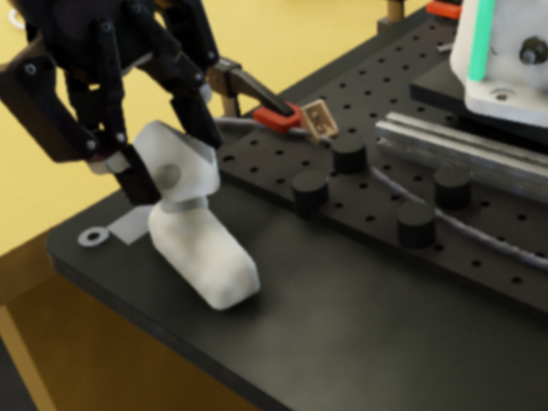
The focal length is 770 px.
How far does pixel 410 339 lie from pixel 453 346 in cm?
2.3

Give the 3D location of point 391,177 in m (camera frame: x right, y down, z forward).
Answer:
(0.077, -0.019, 0.501)

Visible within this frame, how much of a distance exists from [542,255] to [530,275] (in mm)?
20

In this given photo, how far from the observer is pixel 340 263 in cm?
45.4

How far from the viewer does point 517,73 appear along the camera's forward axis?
472mm

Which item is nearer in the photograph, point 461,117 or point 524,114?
point 524,114

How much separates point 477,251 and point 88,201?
32.0 centimetres

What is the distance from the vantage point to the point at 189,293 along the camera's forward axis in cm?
45.3

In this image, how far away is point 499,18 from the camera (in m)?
0.46

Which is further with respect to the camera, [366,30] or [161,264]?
[366,30]

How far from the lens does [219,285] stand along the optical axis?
421mm

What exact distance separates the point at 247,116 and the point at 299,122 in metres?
0.07

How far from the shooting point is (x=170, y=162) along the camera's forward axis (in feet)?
1.50

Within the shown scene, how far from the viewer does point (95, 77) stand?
1.367 ft

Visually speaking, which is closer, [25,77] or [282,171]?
[25,77]

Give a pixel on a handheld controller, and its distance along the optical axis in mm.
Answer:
(178, 175), 455 mm

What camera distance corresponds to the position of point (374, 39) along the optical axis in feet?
2.30

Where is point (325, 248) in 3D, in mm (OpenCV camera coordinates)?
(32, 26, 468)
